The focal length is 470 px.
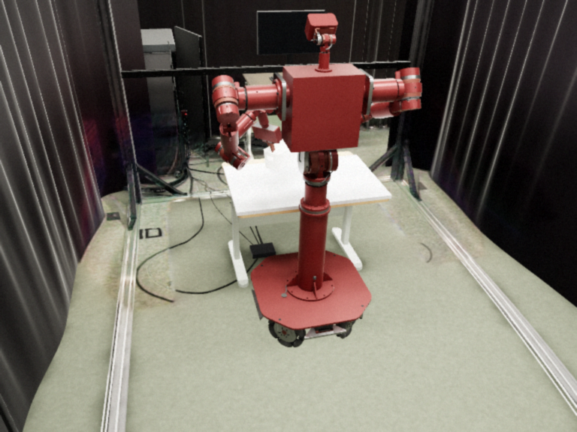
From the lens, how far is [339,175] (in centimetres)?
258.5

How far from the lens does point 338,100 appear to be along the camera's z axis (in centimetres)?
181.1

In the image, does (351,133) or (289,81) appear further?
(351,133)

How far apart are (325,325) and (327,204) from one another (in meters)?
0.56

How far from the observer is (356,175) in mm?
2590

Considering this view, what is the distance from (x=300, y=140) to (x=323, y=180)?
234 mm

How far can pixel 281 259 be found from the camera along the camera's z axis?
8.429 ft

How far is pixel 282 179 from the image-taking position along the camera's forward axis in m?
2.53

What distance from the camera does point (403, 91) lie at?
190.6 cm

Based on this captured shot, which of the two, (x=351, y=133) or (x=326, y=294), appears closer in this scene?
(x=351, y=133)

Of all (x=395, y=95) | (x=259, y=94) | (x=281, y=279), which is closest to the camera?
(x=259, y=94)

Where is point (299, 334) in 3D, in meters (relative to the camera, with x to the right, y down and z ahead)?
(0.052, 0.565, 2.234)

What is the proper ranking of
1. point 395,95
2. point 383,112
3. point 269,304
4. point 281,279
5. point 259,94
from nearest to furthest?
point 259,94 < point 395,95 < point 383,112 < point 269,304 < point 281,279

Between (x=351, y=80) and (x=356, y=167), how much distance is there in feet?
3.07

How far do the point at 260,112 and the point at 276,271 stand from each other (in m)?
0.84

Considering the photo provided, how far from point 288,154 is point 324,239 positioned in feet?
1.54

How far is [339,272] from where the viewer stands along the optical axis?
2489 millimetres

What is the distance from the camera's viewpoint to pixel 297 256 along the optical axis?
102.19 inches

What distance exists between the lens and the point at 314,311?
2.24 m

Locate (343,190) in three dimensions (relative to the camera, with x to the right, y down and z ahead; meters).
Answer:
(0.287, -0.131, 2.444)

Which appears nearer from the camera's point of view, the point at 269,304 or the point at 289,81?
the point at 289,81

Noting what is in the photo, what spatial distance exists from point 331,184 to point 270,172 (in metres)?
0.35

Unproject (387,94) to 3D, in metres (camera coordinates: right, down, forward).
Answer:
(0.397, -0.488, 1.892)
